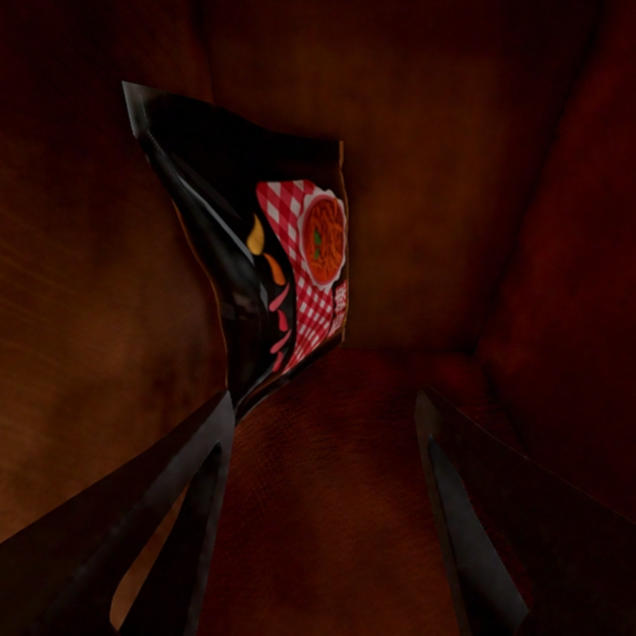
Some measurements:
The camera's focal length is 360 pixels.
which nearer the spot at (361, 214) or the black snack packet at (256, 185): black snack packet at (256, 185)
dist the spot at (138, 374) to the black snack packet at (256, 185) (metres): 0.10
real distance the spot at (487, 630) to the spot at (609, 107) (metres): 0.23
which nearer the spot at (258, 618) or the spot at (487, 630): spot at (487, 630)
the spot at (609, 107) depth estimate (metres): 0.17
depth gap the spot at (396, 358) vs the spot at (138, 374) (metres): 0.16
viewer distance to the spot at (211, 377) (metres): 0.24
